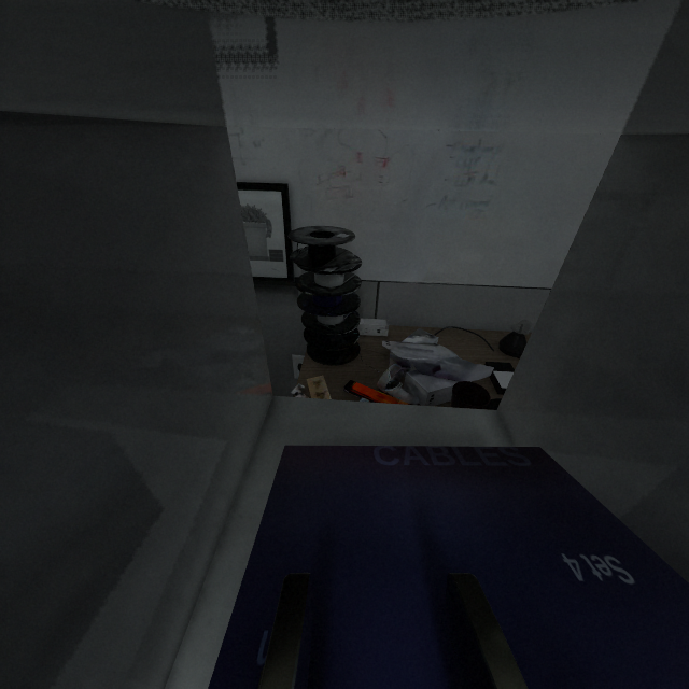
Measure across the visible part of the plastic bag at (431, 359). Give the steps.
Physical size ~ 31.0 cm
Opposite edges: (388, 350), (491, 372)
Apparent size = sqrt((491 - 388)**2 + (372 - 350)**2) = 105 px
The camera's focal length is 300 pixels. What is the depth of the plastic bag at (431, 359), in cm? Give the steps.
Distance from the camera = focal length * physical size / apparent size = 300 * 31.0 / 105 = 88.6 cm
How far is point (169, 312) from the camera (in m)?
0.170
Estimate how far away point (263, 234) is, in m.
1.057
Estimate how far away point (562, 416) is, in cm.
25.7
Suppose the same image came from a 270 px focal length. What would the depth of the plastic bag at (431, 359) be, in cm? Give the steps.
Distance from the camera = focal length * physical size / apparent size = 270 * 31.0 / 105 = 79.7 cm
